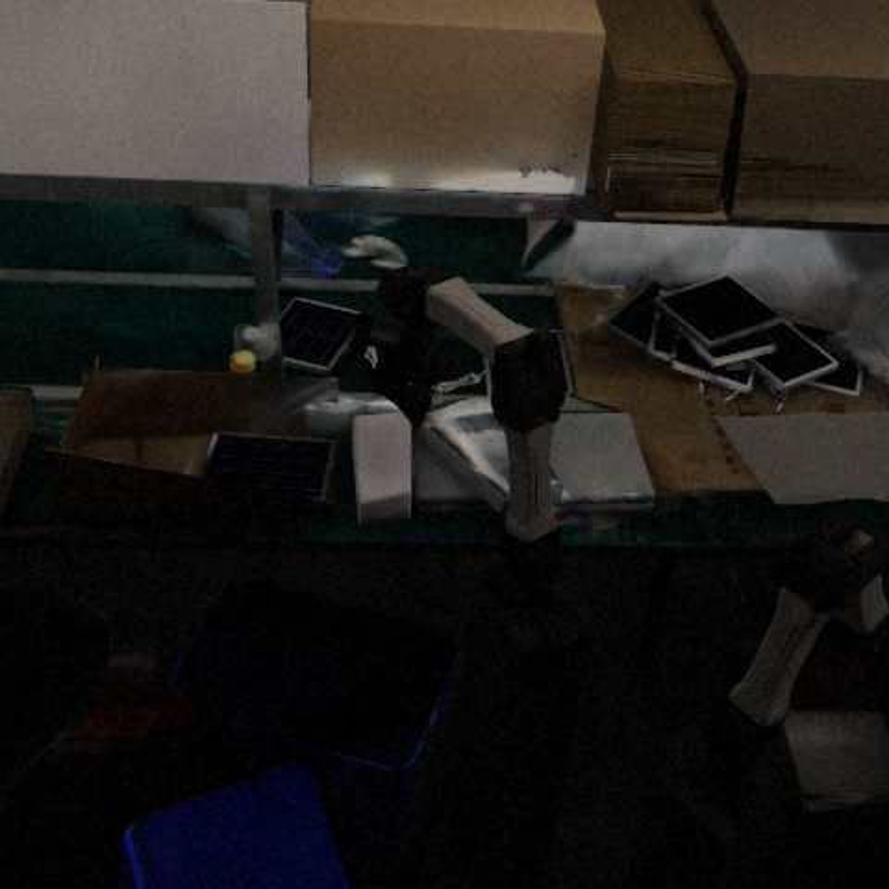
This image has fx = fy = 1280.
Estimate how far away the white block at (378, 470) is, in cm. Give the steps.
Real span ≈ 9.7 cm
Edge pixels: (354, 470), (410, 470)
Span in pixels = 410 − 354 = 56 px
Distance = focal length × real span / span in pixels = 1280 × 9.7 / 56 = 221.7 cm
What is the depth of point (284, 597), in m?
2.554
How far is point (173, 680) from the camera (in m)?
2.343
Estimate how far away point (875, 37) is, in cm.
221.3
